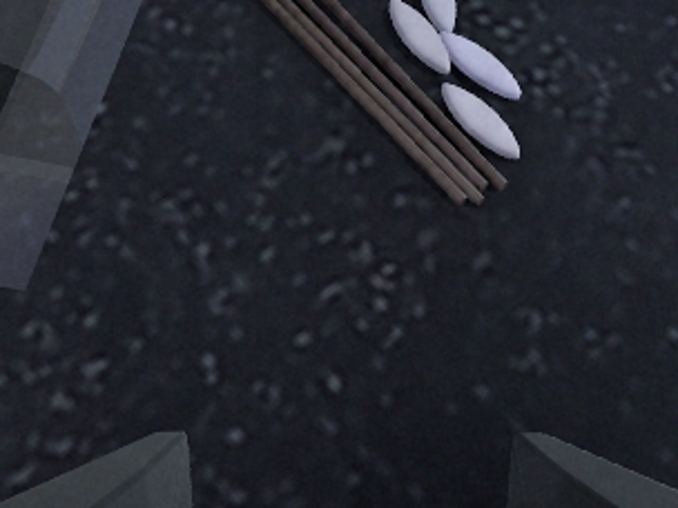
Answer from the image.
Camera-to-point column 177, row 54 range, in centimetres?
~18.2cm
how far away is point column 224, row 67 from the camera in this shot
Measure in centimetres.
~18.0cm
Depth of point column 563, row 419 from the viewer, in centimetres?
~14.8cm
